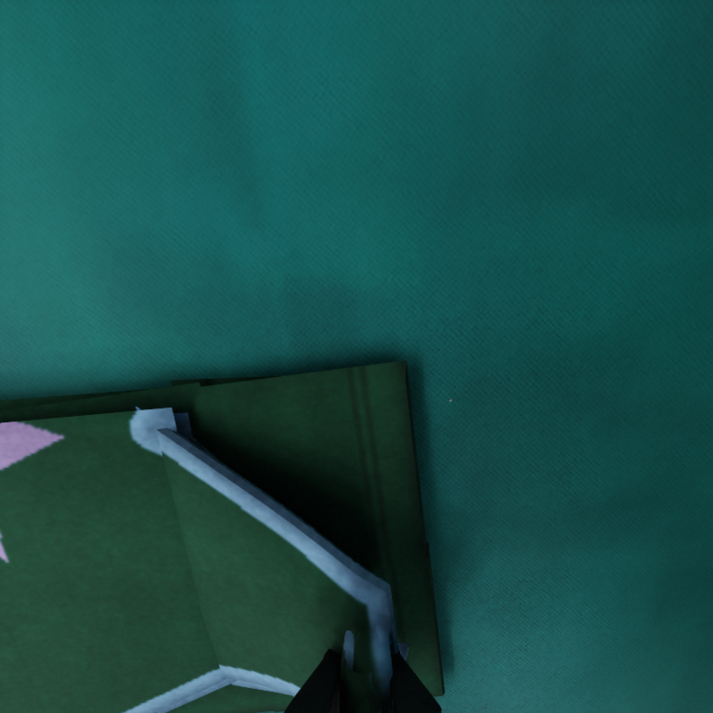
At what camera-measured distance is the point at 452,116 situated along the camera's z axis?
0.122 metres

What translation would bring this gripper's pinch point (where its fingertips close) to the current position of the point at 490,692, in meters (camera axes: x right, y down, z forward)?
(0.060, 0.055, 0.059)

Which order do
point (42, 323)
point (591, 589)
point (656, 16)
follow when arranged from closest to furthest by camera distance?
point (656, 16), point (42, 323), point (591, 589)

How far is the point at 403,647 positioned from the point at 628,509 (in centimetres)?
10.1

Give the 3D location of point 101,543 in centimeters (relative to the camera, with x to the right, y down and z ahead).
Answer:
(-8.9, 6.6, 14.5)

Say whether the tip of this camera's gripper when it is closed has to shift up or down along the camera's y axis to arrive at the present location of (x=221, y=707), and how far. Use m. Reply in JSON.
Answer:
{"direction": "down", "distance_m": 0.054}

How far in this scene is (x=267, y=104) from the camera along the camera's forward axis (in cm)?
12.1

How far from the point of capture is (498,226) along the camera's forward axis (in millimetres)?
131

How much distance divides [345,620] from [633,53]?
0.183 meters

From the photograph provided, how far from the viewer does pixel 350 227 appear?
13.1 cm

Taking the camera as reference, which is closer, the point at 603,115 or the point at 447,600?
the point at 603,115

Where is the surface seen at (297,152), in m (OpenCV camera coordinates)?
(-0.018, -0.061, 0.125)

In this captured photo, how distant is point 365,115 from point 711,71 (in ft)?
0.326

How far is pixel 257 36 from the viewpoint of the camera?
0.116 m

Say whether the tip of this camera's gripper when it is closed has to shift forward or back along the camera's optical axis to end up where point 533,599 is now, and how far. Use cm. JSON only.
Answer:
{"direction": "forward", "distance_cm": 4.3}

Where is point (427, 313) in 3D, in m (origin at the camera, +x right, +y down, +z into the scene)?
(0.024, -0.014, 0.139)

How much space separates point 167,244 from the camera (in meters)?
0.132

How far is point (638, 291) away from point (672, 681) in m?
0.184

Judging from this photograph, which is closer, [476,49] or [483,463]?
[476,49]

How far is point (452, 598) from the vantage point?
0.174 m

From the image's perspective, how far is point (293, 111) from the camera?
0.121 m

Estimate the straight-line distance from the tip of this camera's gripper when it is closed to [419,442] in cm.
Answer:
7.4

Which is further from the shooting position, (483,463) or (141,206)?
(483,463)

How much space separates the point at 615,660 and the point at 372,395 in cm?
17.0

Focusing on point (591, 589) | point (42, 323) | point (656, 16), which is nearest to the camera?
point (656, 16)

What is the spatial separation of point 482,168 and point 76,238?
0.423 ft

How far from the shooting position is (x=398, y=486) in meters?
0.148
